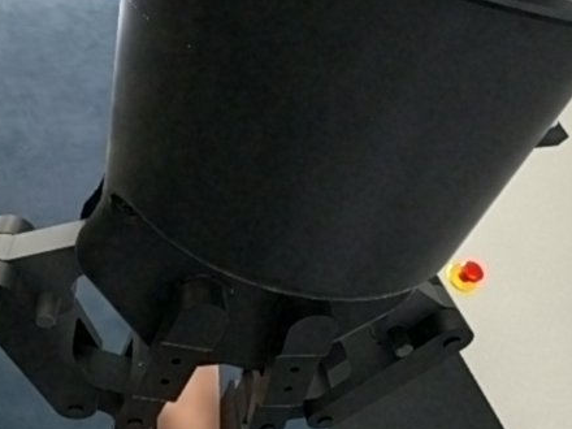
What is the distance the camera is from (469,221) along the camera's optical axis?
81 mm

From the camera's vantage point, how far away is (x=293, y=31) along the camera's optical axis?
0.057m

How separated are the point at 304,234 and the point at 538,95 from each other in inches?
1.28

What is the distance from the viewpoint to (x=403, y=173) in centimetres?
6.6

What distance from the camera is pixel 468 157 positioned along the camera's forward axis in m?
0.068

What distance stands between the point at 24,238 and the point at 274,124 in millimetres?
75

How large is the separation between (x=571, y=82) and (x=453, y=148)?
1.7 cm

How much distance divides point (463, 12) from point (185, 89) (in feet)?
0.107

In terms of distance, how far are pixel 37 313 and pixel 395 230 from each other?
81 millimetres

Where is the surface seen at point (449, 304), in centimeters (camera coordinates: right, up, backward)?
(4.4, -2.7, -14.0)

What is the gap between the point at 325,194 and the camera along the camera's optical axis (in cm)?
6.6

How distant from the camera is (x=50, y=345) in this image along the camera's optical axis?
106mm

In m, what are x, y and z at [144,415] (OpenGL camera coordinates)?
(-0.043, -0.061, -0.132)

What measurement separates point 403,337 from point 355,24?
101 millimetres

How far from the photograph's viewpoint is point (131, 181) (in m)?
0.078

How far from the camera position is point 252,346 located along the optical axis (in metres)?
0.123

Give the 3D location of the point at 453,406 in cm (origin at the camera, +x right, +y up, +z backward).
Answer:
(34.3, -41.6, -103.1)

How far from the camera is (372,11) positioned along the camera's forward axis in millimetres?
55
